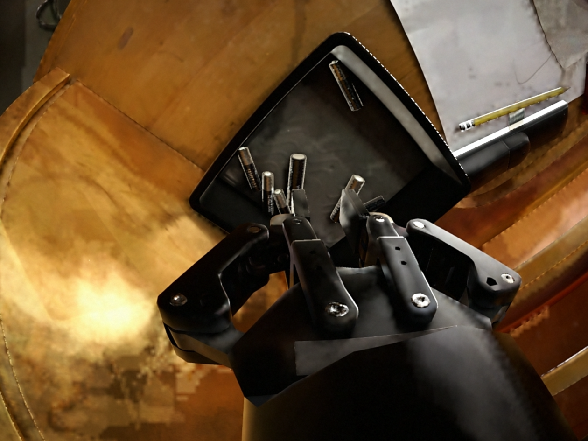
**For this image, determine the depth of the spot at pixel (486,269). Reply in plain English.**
Maybe 9.6 cm.

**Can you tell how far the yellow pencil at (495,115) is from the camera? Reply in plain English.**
Somewhere near 23.7 cm.

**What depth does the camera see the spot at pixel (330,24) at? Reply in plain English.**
Looks like 18.7 cm.

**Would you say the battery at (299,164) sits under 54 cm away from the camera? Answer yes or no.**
yes

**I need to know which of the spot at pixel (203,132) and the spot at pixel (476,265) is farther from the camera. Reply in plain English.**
It would be the spot at pixel (203,132).

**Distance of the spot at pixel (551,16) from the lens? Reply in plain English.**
I'd say 15.7 cm.

